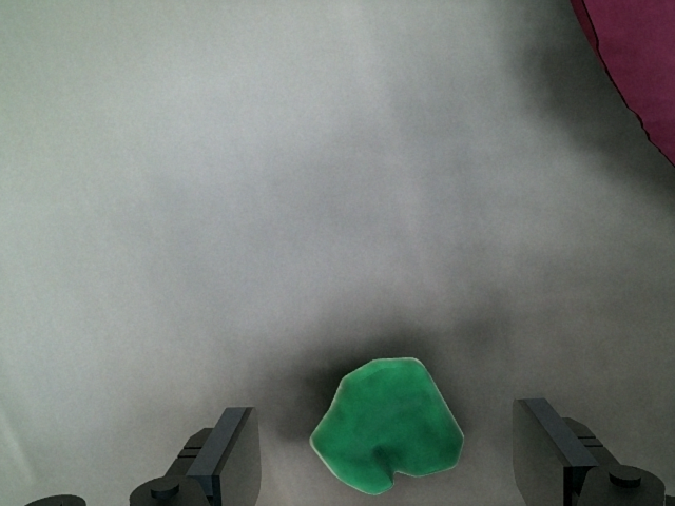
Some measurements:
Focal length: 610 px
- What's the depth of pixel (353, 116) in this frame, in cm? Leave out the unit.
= 16.0
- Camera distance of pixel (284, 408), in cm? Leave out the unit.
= 17.1
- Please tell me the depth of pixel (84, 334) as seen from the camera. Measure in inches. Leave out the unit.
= 6.7
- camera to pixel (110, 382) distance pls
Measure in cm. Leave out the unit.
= 17.2
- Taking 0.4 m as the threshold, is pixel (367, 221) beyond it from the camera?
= no
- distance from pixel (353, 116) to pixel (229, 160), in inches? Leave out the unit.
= 1.4
